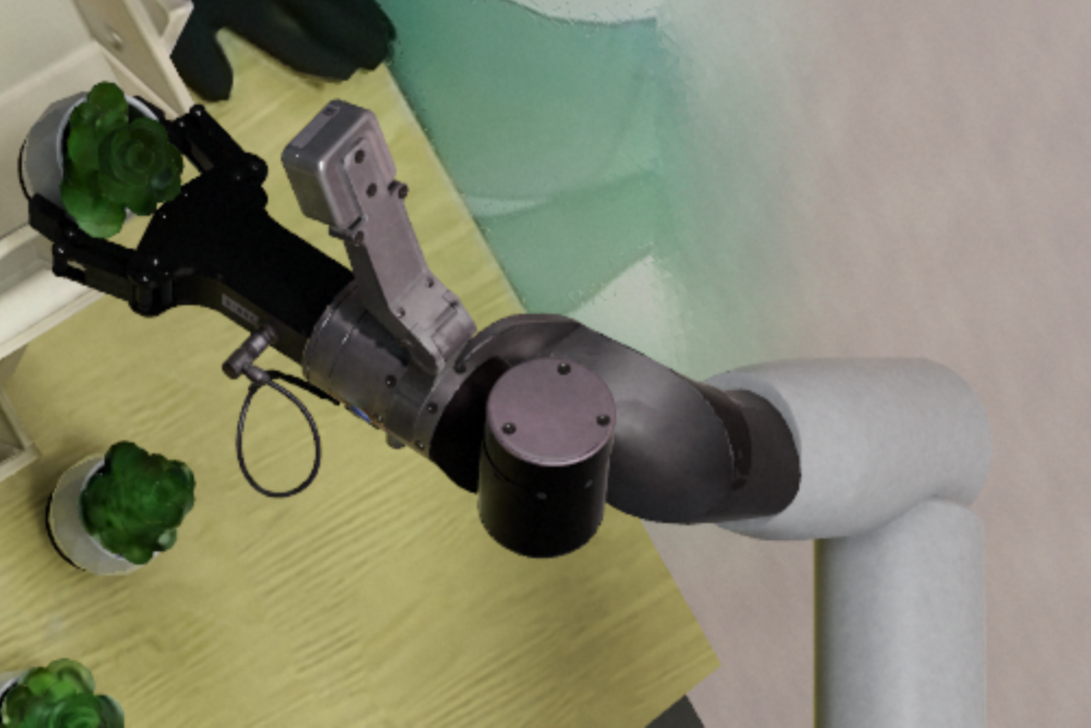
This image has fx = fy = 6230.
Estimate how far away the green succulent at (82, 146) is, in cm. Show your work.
Real size ≈ 6.6 cm
Opposite edges: (51, 102), (134, 217)
Size in pixels = √((134 − 51)² + (217 − 102)²) = 142 px
Distance = focal length × real size ÷ size in pixels = 6230 × 6.6 ÷ 142 = 289.6 cm
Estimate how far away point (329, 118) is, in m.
2.720
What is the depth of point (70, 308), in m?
3.088
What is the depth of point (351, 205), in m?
2.723
